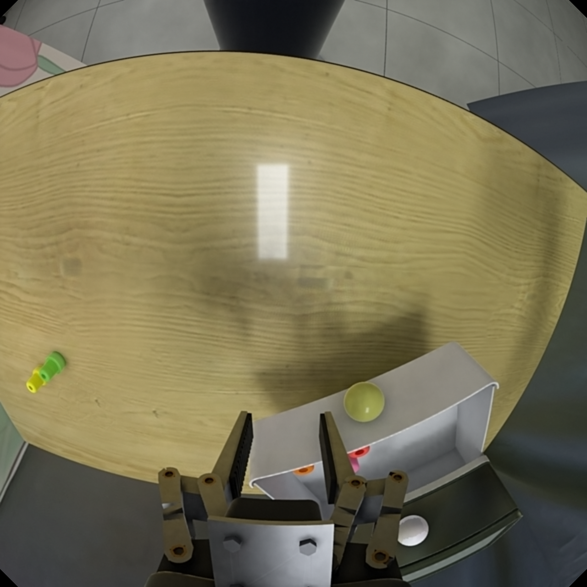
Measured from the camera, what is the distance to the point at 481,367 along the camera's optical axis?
17.2 centimetres

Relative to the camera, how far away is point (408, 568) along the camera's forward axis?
133mm

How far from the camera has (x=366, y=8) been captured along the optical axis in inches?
25.07

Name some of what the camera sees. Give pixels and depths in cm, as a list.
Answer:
- green stepped cylinder [53, 362]: 24.3 cm

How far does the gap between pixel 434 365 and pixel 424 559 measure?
0.325 m

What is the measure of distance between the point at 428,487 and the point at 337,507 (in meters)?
0.186

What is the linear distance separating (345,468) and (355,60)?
1.137 metres

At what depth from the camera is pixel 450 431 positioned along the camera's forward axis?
0.261 metres

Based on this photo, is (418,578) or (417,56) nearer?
(418,578)

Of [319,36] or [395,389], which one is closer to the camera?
[395,389]

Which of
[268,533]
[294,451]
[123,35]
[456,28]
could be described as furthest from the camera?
[456,28]

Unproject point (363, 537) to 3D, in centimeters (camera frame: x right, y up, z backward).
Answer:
(6.4, -22.0, -17.6)

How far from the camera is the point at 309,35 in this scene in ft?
0.778

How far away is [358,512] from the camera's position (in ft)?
0.311

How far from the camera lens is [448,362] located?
190 millimetres

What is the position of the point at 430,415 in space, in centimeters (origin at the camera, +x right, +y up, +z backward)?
(9.2, -8.2, -15.8)

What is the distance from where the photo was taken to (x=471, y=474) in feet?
0.605
